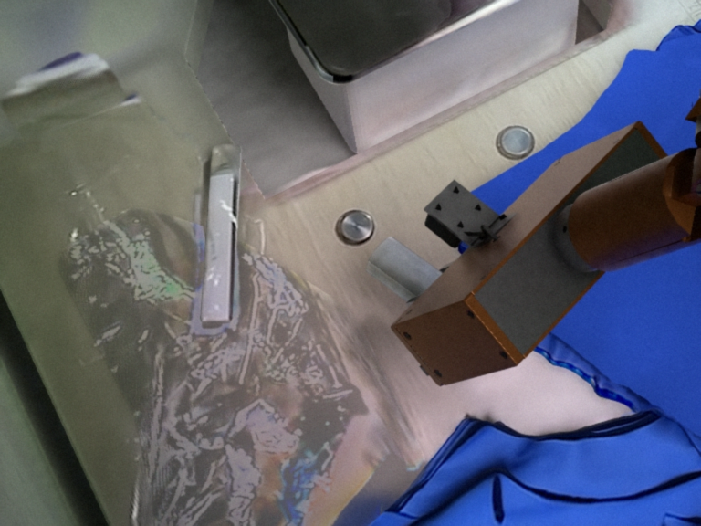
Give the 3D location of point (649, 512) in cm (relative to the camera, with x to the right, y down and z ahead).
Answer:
(17.7, 14.7, 95.4)

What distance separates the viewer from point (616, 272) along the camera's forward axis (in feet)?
3.325

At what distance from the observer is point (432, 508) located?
3.157 ft

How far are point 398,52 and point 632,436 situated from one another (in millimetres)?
273

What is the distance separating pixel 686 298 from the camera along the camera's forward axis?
100.3 centimetres

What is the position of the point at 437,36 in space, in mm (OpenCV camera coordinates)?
(54, -140, 997)

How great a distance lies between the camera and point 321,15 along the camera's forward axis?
100.5 centimetres

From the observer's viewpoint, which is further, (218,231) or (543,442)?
(218,231)

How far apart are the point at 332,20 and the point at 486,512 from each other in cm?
31.5

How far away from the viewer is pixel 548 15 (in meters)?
1.082

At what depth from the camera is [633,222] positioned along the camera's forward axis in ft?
2.504

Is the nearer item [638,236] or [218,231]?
[638,236]

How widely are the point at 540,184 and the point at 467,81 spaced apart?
0.690ft

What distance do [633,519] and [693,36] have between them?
13.34 inches

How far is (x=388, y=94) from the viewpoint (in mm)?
1067

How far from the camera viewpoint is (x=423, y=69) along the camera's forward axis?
1.063 m
